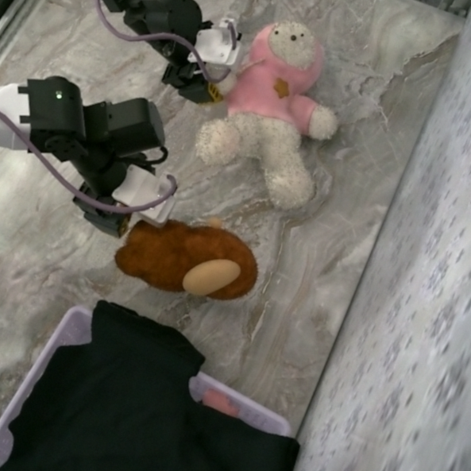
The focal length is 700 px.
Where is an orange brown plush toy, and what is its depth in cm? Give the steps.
Position in the image: (202, 254)
Opposite edges: (123, 243), (257, 266)
Size in the image = sqrt((257 - 123)^2 + (266 - 243)^2) = 136 px
Physical size ≈ 18.3 cm
Distance = focal length * physical size / size in the image = 700 * 18.3 / 136 = 94.2 cm
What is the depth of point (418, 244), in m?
0.72
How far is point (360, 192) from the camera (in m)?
1.12
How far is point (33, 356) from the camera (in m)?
1.02
